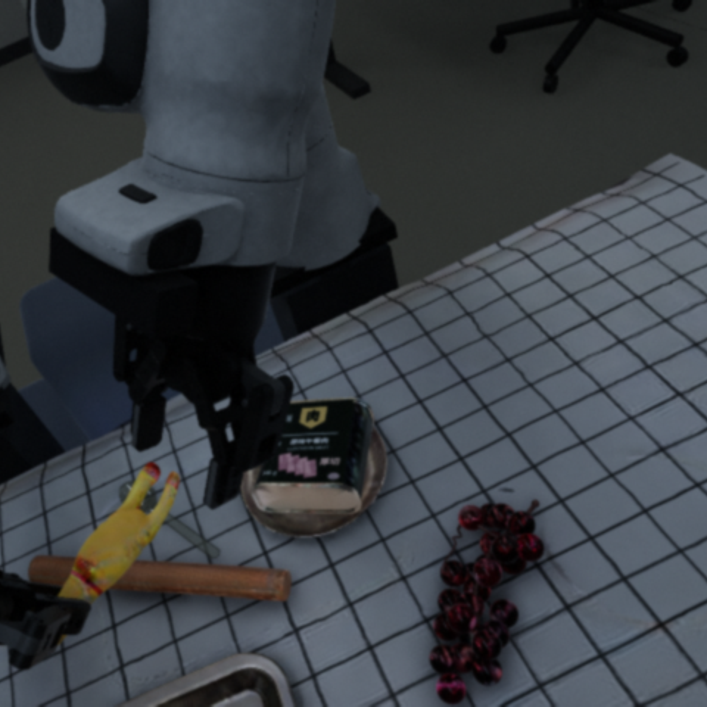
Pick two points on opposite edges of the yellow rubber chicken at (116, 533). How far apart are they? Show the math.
Real size ≈ 3.4 cm
Endpoints: (102, 522), (141, 552)
Apparent size = sqrt((141 - 102)^2 + (552 - 522)^2) = 49 px
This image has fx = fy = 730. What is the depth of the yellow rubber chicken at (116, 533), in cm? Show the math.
Depth = focal length * real size / apparent size = 730 * 3.4 / 49 = 50.7 cm
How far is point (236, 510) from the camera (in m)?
0.67
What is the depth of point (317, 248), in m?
0.84
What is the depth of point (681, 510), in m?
0.56
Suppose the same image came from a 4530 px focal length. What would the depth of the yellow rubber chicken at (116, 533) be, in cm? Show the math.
Depth = focal length * real size / apparent size = 4530 * 3.4 / 49 = 314.3 cm
